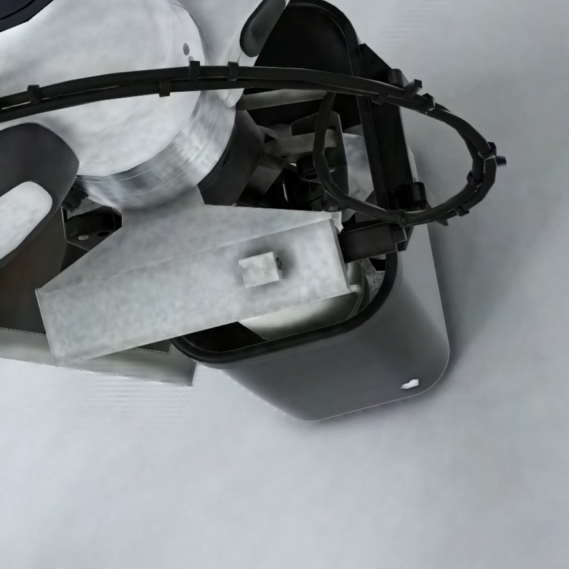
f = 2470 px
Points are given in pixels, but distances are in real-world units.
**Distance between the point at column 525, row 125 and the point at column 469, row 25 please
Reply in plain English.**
It comes to 74 millimeters.

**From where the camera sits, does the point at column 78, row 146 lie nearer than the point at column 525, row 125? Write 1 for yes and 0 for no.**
1

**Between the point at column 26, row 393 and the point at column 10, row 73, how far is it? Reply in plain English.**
Looks like 556 millimeters.

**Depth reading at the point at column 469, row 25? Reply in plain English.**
1442 millimeters.

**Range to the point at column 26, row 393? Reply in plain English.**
1451 millimeters or so.

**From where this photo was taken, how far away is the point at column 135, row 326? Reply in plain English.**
The depth is 1048 millimeters.

